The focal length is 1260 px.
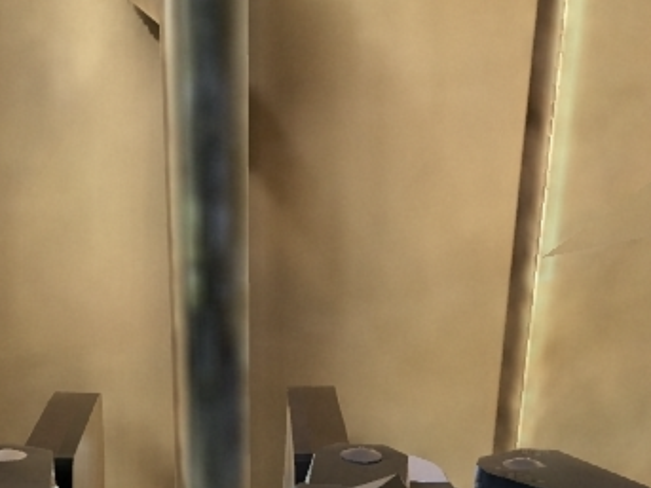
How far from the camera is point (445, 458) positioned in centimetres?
26.3

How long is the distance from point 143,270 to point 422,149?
55mm

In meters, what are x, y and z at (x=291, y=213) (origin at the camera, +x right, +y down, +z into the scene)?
(-0.006, -0.005, 0.222)

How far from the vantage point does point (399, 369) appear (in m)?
0.247

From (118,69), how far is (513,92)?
75 mm

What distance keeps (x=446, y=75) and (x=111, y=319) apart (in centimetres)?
7.3

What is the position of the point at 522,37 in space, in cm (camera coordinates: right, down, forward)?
(3.5, -3.7, 22.7)

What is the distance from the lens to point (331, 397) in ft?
0.611

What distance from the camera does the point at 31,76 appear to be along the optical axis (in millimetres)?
191

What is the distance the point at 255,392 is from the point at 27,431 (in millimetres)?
43

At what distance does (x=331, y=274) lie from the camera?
0.758 feet

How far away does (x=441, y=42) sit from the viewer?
0.220 m

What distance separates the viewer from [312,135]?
21.7cm

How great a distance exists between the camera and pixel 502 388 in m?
0.268

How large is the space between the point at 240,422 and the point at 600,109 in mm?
95

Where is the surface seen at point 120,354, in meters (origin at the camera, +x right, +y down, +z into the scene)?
(-0.036, 0.019, 0.218)

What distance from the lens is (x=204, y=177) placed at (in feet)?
0.566
